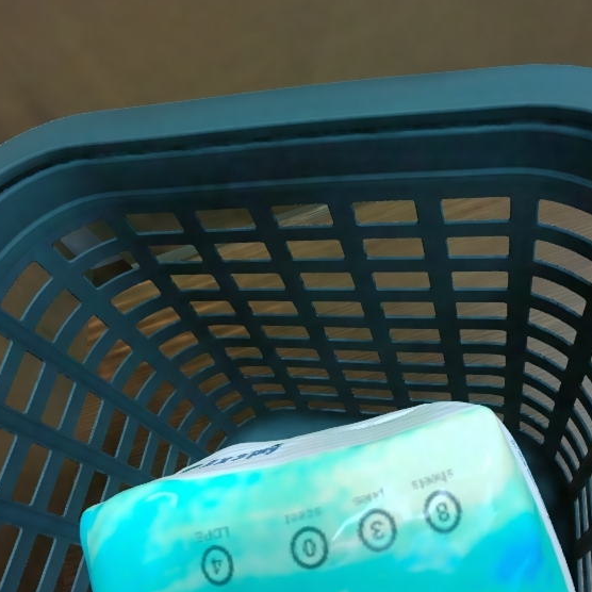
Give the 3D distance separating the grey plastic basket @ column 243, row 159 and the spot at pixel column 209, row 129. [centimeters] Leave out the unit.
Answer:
1.7
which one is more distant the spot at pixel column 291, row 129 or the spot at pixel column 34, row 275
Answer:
spot at pixel column 34, row 275
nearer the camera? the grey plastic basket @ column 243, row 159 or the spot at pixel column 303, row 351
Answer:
grey plastic basket @ column 243, row 159
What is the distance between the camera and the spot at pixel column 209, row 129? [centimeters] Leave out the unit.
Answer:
23.7
